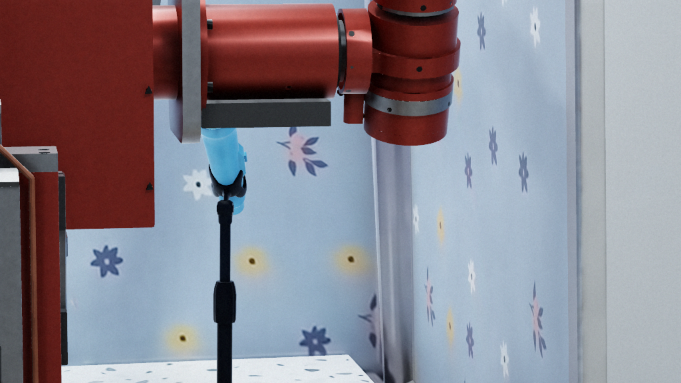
> Relative to the camera, is the black stand seen at (227, 318) farther off than the surface at (629, 86)? (yes/no)
no
> Along the viewing direction, how far away is the surface at (574, 249)? No need to be exact. Answer in a sentence.
That's 1.9 m.
> Who is nearer to the camera, the surface at (410, 300) or the blue microphone seen at (223, 154)? Tell me briefly.
The blue microphone seen at (223, 154), it seems.
> Which one's nearer, the surface at (524, 121) or the surface at (412, 378)? Answer in a sentence.
The surface at (524, 121) is the nearer one.
